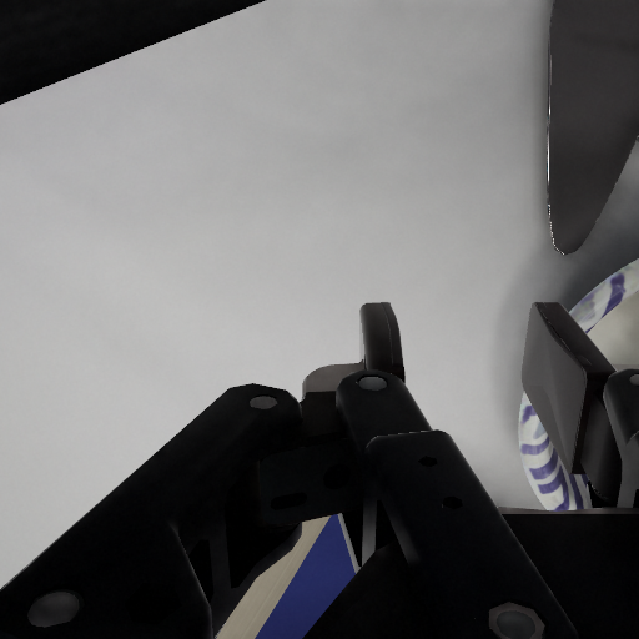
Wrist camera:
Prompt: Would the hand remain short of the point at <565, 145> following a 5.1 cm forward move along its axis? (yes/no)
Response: yes

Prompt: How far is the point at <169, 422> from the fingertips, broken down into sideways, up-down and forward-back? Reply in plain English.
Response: 10.0 cm left, 10.3 cm down and 13.0 cm forward in the hand's frame.

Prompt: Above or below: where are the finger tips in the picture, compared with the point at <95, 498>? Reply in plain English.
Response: The finger tips appear above the point at <95, 498> in the picture.

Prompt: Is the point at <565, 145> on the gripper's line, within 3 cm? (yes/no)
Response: no

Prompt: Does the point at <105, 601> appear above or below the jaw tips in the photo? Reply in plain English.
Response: In the photo, the point at <105, 601> is below the jaw tips.

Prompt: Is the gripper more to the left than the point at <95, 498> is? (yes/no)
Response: no

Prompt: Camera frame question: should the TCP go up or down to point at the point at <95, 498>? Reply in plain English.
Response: Down, in the image.

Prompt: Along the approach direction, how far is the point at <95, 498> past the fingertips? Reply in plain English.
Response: 12.9 cm more.

